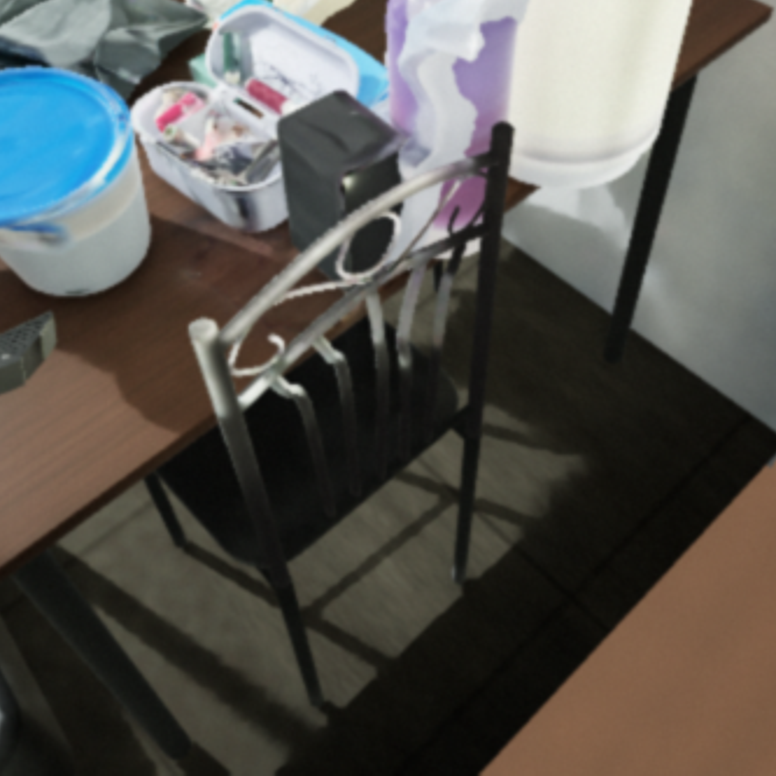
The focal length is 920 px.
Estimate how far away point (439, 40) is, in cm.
67.5
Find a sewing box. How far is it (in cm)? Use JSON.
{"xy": [292, 40], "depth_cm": 97.4}
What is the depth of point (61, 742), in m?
1.191
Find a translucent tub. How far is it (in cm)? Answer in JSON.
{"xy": [85, 243], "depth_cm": 81.4}
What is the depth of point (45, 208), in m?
0.749
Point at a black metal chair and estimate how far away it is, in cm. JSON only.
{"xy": [334, 453], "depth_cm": 106.0}
